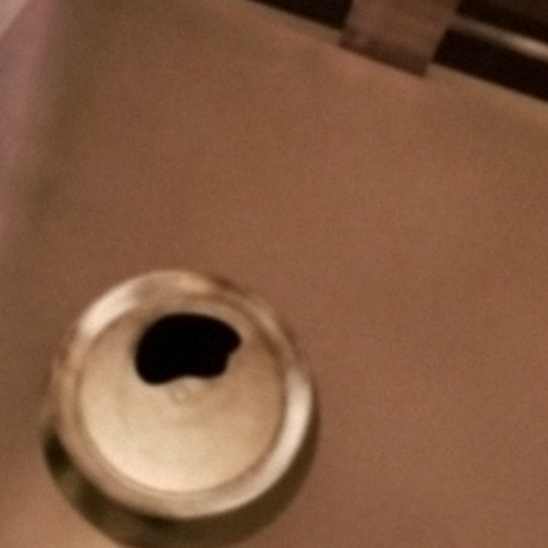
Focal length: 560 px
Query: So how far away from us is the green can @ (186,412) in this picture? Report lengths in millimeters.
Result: The range from the camera to the green can @ (186,412) is 112 mm.
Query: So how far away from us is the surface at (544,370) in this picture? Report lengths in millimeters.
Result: The range from the camera to the surface at (544,370) is 270 mm.
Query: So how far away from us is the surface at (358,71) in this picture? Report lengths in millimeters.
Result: The range from the camera to the surface at (358,71) is 340 mm.
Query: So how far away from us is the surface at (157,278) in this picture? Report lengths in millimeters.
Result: The range from the camera to the surface at (157,278) is 122 mm.
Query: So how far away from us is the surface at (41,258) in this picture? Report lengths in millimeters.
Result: The range from the camera to the surface at (41,258) is 254 mm.
